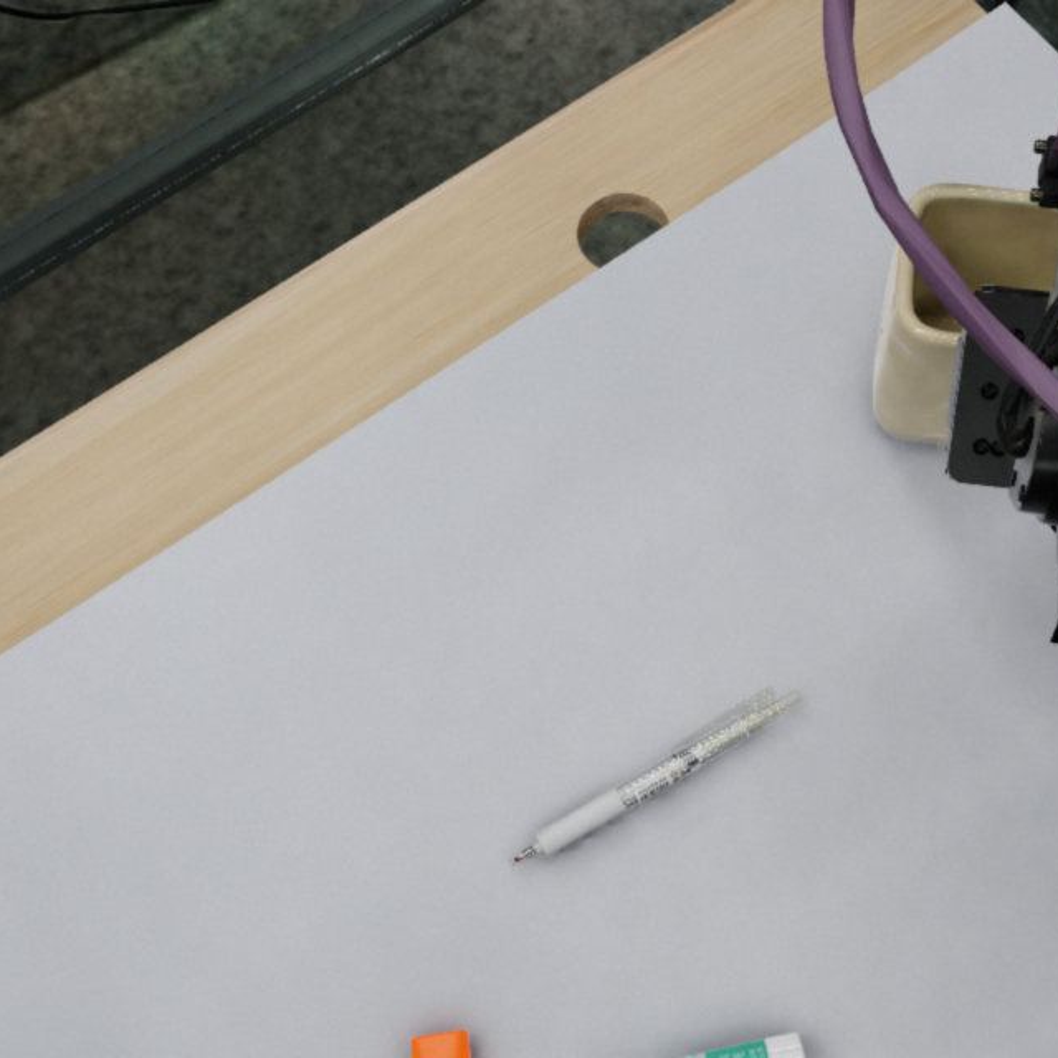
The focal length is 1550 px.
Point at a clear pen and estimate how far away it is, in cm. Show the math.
Position in the image: (662, 776)
Opposite edges: (542, 846), (778, 698)
Apparent size = sqrt((778 - 542)^2 + (846 - 698)^2) = 279 px
Physical size ≈ 12.2 cm
Distance from the camera = focal length * physical size / apparent size = 1550 * 12.2 / 279 = 67.8 cm
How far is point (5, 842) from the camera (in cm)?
67.9
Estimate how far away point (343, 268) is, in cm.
81.3
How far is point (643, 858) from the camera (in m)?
0.68
